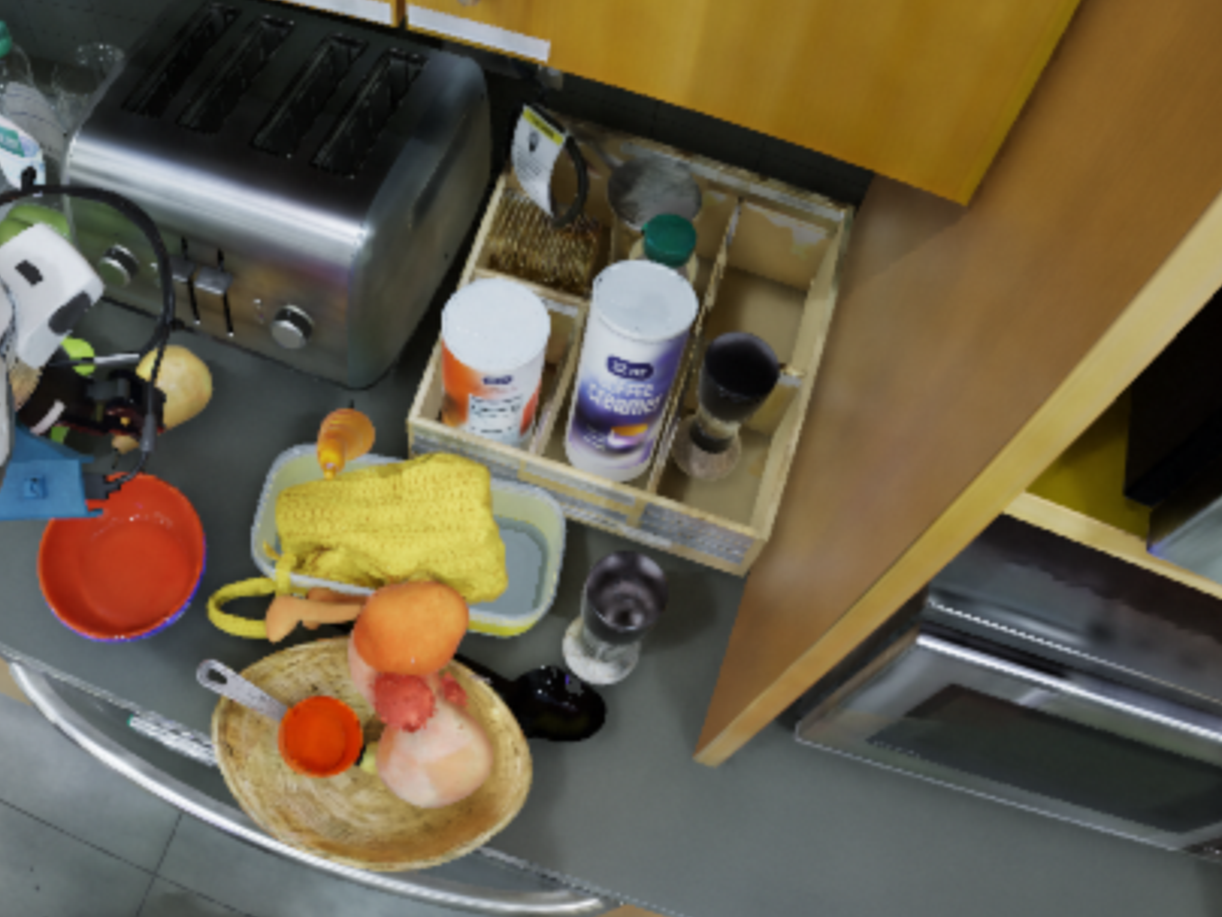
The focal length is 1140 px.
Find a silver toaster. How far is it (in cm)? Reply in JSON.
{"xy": [270, 213], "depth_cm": 84.2}
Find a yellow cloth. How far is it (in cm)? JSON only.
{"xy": [421, 537], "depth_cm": 86.6}
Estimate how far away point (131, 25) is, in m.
1.088
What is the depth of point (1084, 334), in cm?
31.5
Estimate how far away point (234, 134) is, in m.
0.860
